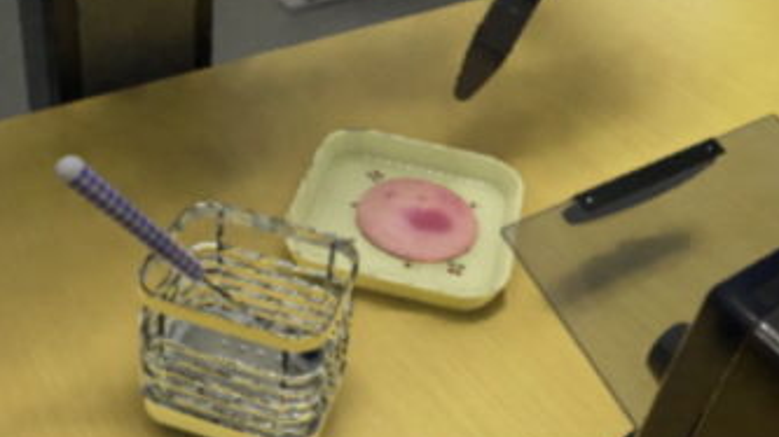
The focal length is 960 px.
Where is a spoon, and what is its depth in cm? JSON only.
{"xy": [136, 230], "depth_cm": 46.6}
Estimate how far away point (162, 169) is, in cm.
70.0
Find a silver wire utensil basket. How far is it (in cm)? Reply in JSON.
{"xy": [214, 391], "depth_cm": 53.0}
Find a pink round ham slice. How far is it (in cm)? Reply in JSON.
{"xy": [443, 230], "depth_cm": 67.4}
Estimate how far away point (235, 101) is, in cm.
78.3
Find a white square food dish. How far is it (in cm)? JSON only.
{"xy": [359, 167], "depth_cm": 72.7}
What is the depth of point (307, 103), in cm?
79.3
